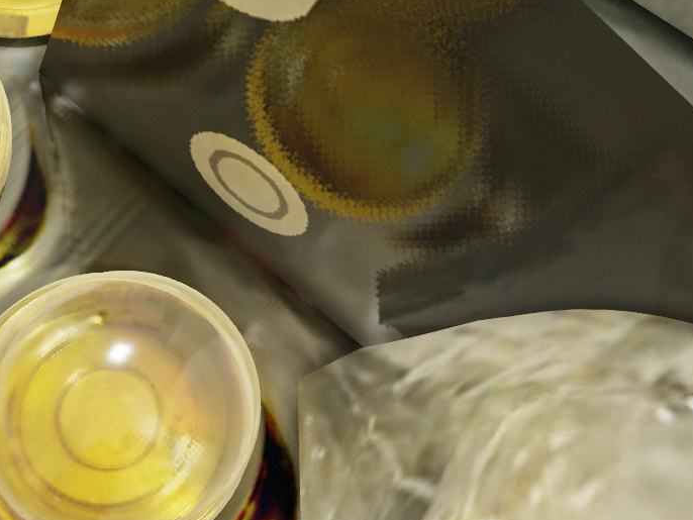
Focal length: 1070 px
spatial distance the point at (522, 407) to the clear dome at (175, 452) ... 7.3 centimetres
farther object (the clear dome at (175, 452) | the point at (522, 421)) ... the clear dome at (175, 452)
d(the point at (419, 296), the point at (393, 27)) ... 8.5 centimetres
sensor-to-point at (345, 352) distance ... 28.6 centimetres
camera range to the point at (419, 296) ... 24.4 centimetres
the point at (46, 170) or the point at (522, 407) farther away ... the point at (46, 170)
